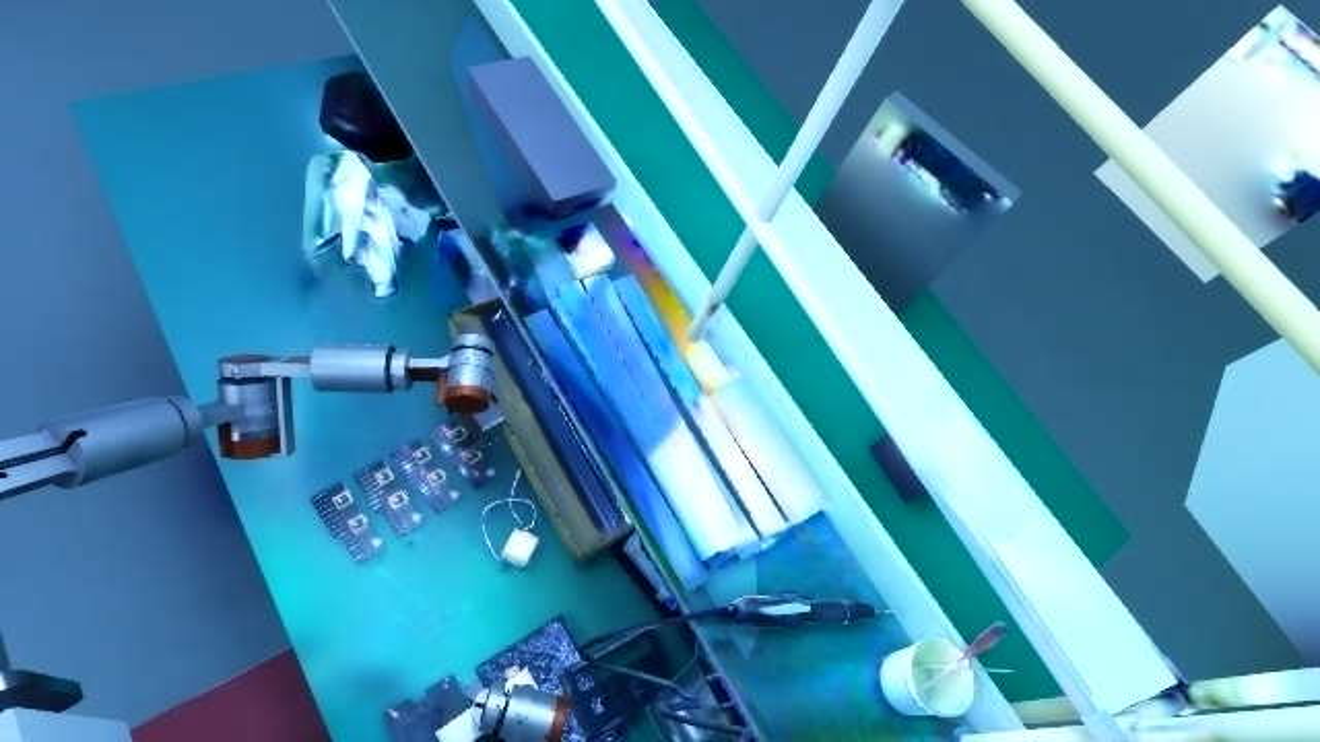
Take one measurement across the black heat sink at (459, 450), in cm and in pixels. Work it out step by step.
Real span ≈ 15.4 cm
Opposite edges: (441, 424), (484, 486)
Span in the image = √((484 - 441)² + (486 - 424)²) = 75 px
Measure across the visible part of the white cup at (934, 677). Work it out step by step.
Real span ≈ 13.4 cm
Opposite edges: (878, 677), (972, 677)
Span in the image = 972 - 878 = 94 px
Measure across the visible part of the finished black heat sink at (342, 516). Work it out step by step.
Real span ≈ 15.3 cm
Opposite edges: (325, 490), (370, 558)
Span in the image = √((370 - 325)² + (558 - 490)²) = 82 px
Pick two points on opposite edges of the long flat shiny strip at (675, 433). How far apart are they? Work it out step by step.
Real span ≈ 53.4 cm
Opposite edges: (595, 276), (733, 545)
Span in the image = √((733 - 595)² + (545 - 276)²) = 302 px
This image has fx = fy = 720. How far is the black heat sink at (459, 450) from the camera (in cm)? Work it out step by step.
Distance from the camera = focal length × real span / span in the image = 720 × 15.4 / 75 = 147.8 cm
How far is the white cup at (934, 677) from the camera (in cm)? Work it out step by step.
Distance from the camera = focal length × real span / span in the image = 720 × 13.4 / 94 = 102.6 cm
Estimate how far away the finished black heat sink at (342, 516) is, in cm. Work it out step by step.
Distance from the camera = focal length × real span / span in the image = 720 × 15.3 / 82 = 134.3 cm
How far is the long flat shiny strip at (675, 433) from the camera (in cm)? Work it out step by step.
Distance from the camera = focal length × real span / span in the image = 720 × 53.4 / 302 = 127.3 cm
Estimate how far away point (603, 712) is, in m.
1.22
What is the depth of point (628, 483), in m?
1.15
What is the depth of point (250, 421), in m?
1.03
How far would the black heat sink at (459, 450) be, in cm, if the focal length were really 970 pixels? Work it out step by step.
Distance from the camera = focal length × real span / span in the image = 970 × 15.4 / 75 = 199.2 cm
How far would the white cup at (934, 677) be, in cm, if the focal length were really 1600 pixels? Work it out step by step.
Distance from the camera = focal length × real span / span in the image = 1600 × 13.4 / 94 = 228.1 cm
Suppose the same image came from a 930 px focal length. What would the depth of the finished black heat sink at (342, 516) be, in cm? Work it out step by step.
Distance from the camera = focal length × real span / span in the image = 930 × 15.3 / 82 = 173.5 cm
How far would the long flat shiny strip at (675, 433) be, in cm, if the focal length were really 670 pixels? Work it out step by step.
Distance from the camera = focal length × real span / span in the image = 670 × 53.4 / 302 = 118.5 cm
